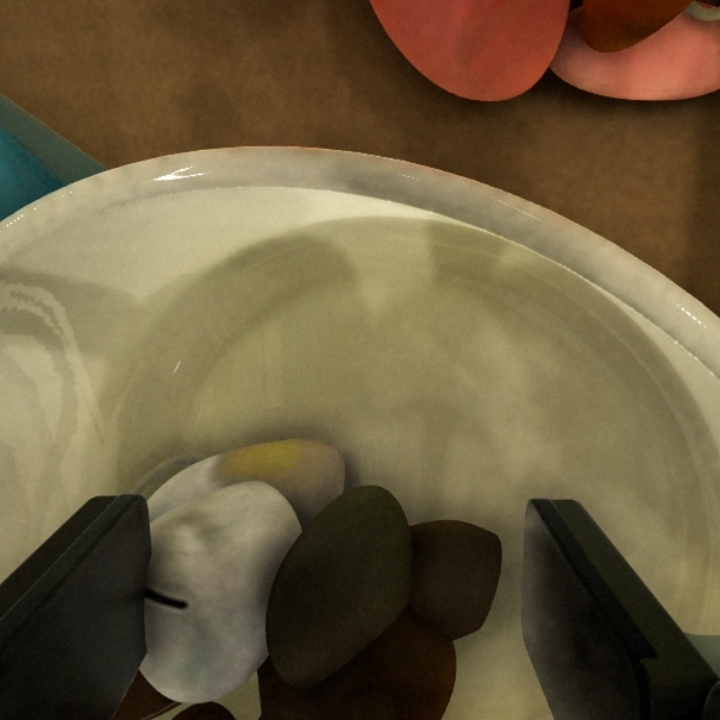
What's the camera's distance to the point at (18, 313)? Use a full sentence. Relative to the camera, the point at (18, 313) sits at a depth of 3.2 inches.
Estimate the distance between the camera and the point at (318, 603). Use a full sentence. The distance between the lens and the point at (318, 603) is 3.2 inches.
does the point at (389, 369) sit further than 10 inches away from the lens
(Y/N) N
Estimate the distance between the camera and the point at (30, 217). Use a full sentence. From the lens, the point at (30, 217) is about 2.5 inches away.
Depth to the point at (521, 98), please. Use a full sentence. The picture puts the point at (521, 98) at a depth of 4.2 inches.
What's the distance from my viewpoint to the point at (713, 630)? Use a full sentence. The point at (713, 630) has a depth from the camera of 4.0 inches.
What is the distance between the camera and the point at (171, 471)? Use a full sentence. Measured from the camera, the point at (171, 471) is 5.2 inches away.
